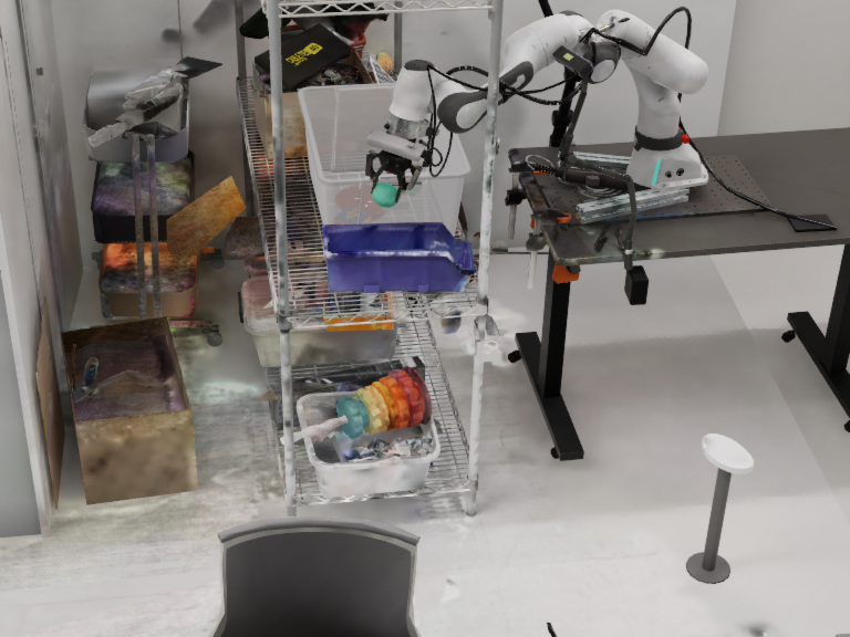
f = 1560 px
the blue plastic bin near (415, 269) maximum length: 0.40 metres
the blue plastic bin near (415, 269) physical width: 0.18 metres
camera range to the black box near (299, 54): 4.46 metres
